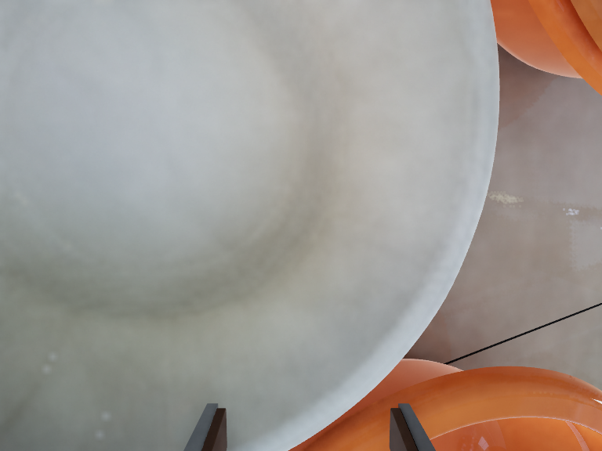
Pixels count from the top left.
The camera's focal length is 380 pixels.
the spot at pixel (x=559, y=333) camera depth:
341 millimeters
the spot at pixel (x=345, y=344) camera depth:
177 millimeters
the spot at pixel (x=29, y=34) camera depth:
202 millimeters
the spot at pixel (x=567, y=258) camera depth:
326 millimeters
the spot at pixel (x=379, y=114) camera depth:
202 millimeters
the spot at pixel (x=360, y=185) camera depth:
219 millimeters
